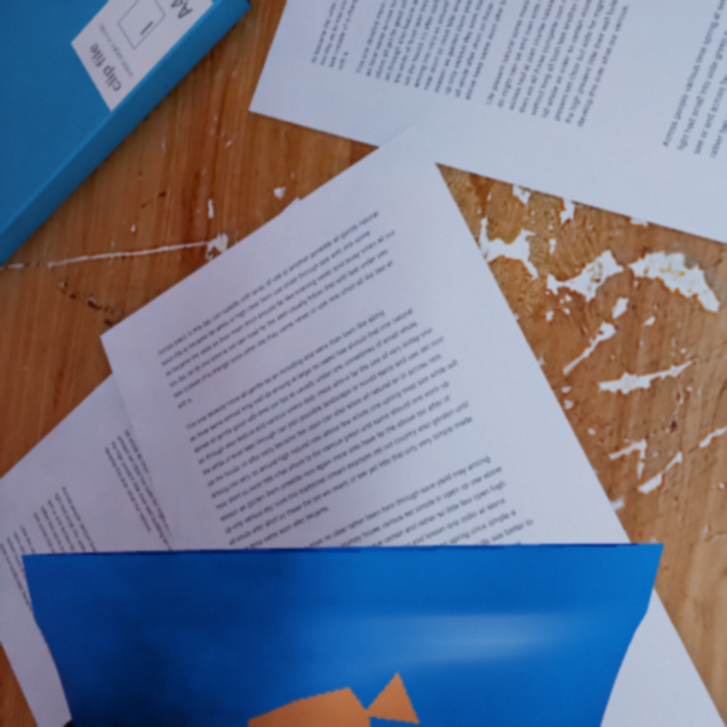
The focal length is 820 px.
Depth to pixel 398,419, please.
37.8 centimetres
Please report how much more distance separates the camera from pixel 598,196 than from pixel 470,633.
26.9 centimetres
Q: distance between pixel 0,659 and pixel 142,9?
37.6 centimetres
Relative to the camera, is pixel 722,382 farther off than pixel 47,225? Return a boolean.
false
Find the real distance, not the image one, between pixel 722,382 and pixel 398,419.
13.8 centimetres
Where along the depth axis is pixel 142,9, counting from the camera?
44.3 centimetres
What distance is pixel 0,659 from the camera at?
47.5 centimetres
